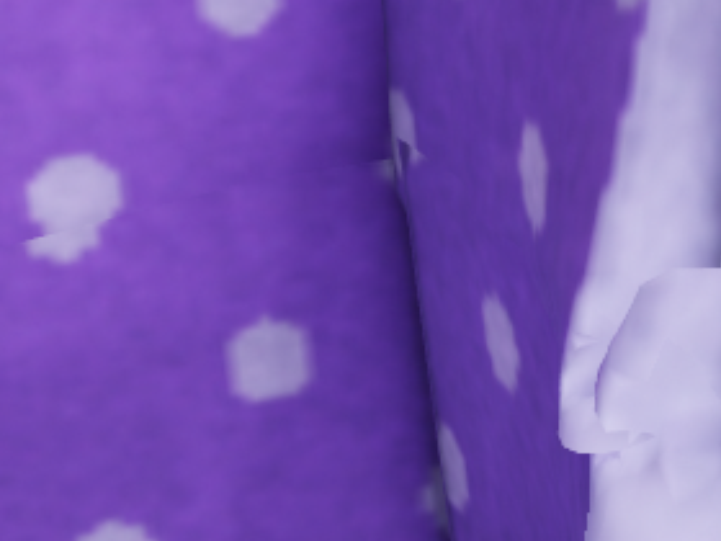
1. depth of point [611, 374]
Answer in centimetres. Return JSON.
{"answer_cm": 15.5}
2. From where the camera is, is point [709, 390] the more distant one compared to point [459, 423]? Return JSON.
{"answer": false}
3. How far back from the lens is point [390, 498]? Answer in centimetres. Return JSON.
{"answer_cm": 22.6}
4. Give an estimate of the distance between point [552, 1] and point [390, 498]. Answer in centimetres. Return JSON.
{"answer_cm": 6.9}
5. What is the depth value of point [518, 179]? Answer in centimetres. Return JSON.
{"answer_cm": 18.5}
6. Is it the case that point [1, 155] is closer to the camera than point [552, 1]? Return JSON.
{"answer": false}
